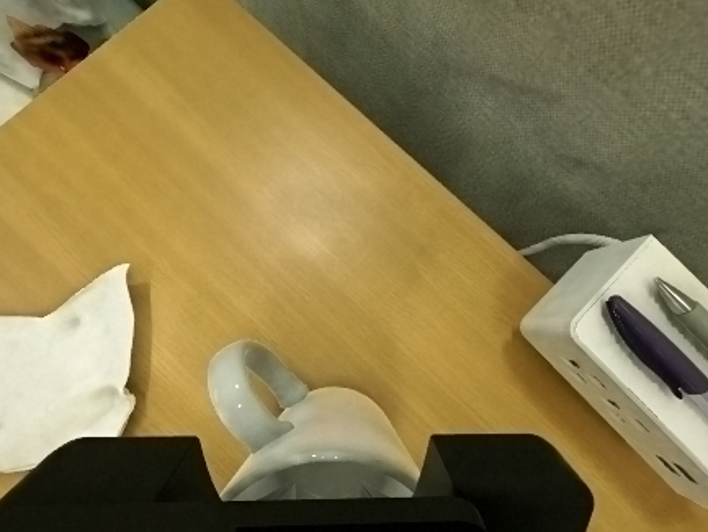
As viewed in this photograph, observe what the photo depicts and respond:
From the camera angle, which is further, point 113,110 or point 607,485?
point 113,110

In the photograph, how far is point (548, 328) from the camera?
0.524 feet

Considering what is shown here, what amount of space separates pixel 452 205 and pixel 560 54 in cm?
11.6

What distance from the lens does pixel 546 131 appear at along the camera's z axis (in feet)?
0.84

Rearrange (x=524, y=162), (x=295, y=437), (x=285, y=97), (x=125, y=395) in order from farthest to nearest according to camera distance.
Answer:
1. (x=524, y=162)
2. (x=285, y=97)
3. (x=125, y=395)
4. (x=295, y=437)

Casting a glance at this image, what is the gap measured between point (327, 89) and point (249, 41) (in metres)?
0.07

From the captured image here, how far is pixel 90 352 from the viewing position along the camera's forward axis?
7.71 inches

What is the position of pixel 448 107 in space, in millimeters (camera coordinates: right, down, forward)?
(94, -152, 310)

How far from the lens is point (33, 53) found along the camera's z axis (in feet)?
1.49

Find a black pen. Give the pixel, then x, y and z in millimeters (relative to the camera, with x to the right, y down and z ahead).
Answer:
(700, 323), at (157, 27, 136)

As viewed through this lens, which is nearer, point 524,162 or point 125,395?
point 125,395

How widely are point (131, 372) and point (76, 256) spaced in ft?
0.30

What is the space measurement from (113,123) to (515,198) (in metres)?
0.36

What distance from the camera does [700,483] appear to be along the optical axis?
144 mm

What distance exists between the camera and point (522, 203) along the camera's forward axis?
328 millimetres

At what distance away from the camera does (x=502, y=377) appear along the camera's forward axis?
0.711ft

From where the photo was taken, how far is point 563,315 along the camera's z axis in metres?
0.15

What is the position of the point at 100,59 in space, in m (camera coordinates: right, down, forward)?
(-0.191, -0.154, 0.248)
